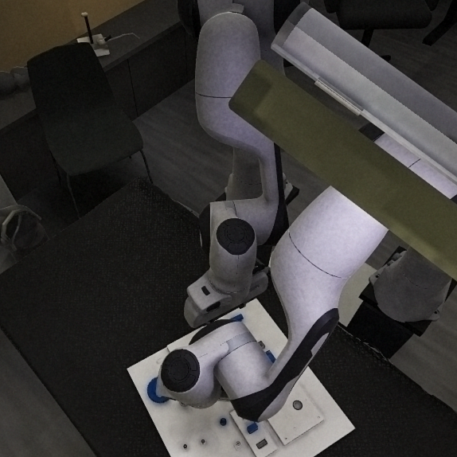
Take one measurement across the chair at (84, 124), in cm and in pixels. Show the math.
Physical size ~ 41.0 cm
Edges: (47, 142), (120, 108)
Size in pixels = sqrt((120 - 47)**2 + (142 - 108)**2) = 81 px
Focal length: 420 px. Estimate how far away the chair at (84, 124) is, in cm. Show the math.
Distance from the camera = focal length * physical size / size in pixels = 420 * 41.0 / 81 = 212.6 cm
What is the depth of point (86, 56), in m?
1.964
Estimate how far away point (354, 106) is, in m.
0.308
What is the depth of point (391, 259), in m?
1.145
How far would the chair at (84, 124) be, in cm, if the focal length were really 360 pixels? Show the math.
Distance from the camera = focal length * physical size / size in pixels = 360 * 41.0 / 81 = 182.2 cm
